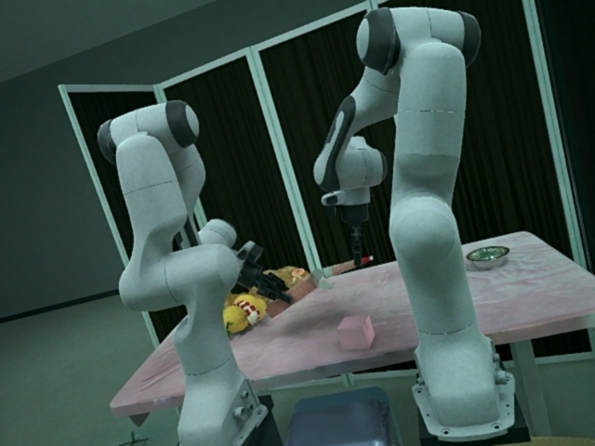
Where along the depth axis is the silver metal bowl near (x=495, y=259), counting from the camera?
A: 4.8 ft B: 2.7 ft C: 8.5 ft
A
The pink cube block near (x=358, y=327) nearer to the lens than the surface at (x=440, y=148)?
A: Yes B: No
B
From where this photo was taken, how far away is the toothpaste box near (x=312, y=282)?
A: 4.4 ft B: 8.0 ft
A
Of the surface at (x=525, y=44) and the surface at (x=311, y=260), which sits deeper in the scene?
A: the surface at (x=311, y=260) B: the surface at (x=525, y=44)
A
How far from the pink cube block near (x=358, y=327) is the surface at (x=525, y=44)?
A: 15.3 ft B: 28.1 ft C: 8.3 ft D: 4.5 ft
D
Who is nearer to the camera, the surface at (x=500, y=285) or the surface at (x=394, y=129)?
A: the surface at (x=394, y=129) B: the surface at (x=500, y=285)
B
